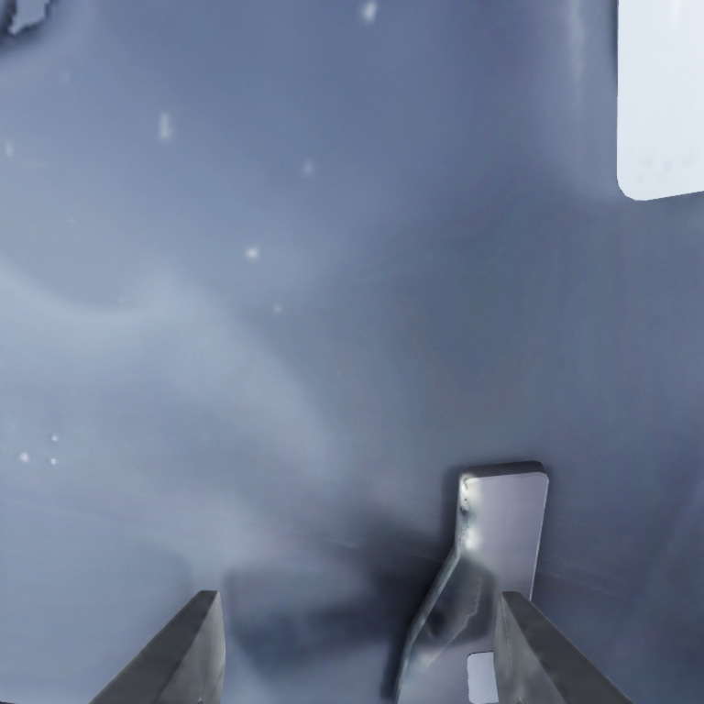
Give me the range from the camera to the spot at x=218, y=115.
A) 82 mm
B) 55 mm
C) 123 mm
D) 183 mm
A
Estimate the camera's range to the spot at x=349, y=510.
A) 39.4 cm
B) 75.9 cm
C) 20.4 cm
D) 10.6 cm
D
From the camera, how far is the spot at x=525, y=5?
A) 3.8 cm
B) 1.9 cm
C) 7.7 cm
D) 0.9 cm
C
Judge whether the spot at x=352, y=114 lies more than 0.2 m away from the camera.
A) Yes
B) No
B
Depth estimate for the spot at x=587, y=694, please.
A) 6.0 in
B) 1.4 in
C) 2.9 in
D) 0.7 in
C
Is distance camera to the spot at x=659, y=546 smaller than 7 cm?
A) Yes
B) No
B
